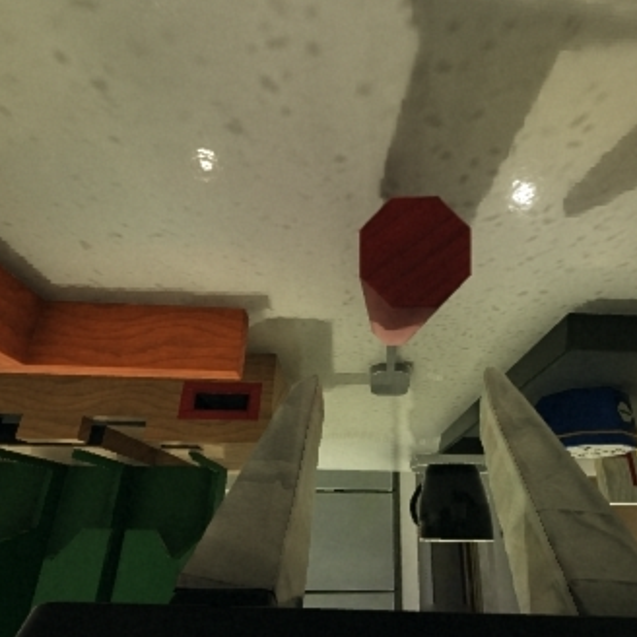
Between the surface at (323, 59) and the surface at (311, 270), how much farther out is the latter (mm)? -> 64
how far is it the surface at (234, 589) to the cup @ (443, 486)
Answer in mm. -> 442
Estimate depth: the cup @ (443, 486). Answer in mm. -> 438
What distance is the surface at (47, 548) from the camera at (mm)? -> 258
